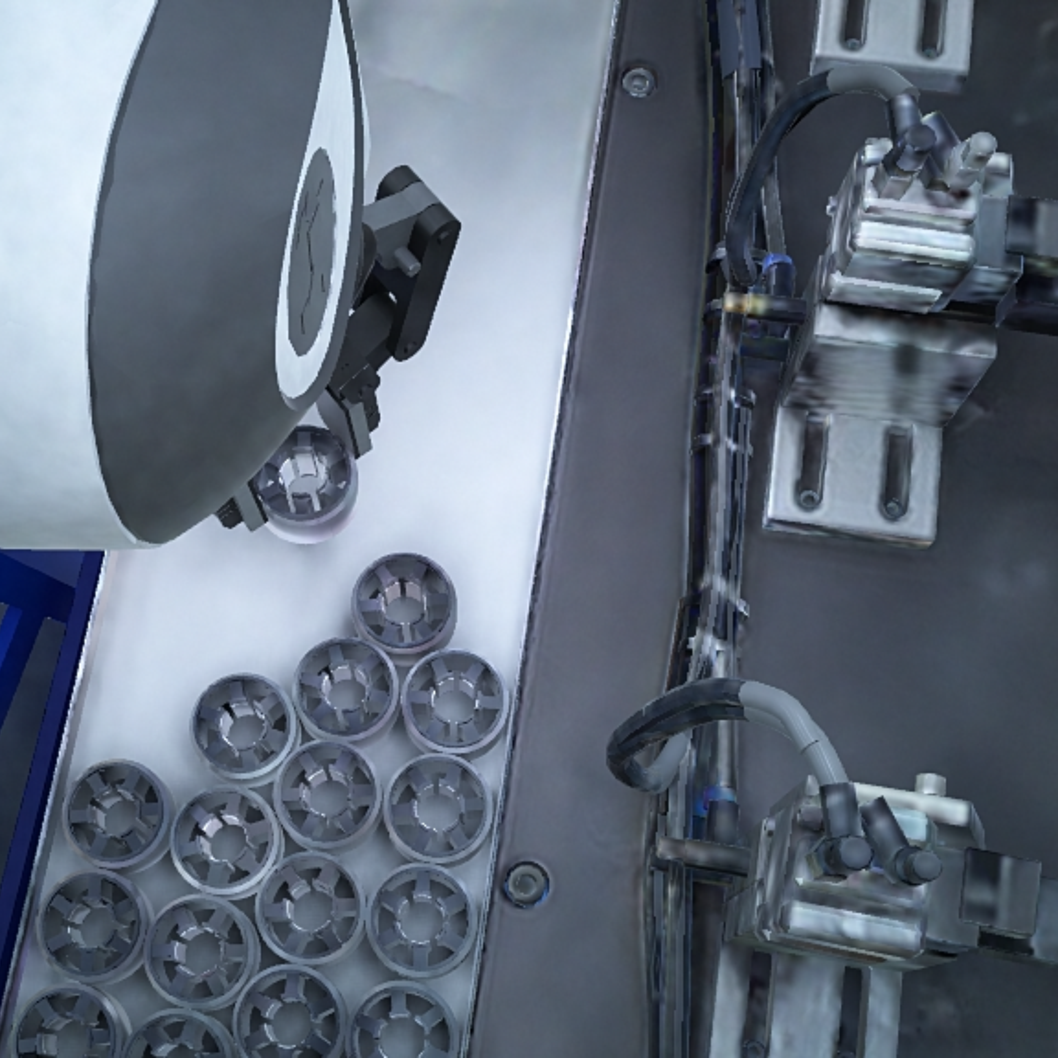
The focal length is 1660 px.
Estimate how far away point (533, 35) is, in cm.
65.1
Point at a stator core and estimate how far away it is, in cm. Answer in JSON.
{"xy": [305, 529], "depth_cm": 53.9}
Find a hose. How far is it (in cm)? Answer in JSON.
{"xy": [676, 708], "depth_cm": 42.0}
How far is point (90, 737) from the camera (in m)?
0.573
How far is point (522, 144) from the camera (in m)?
0.636
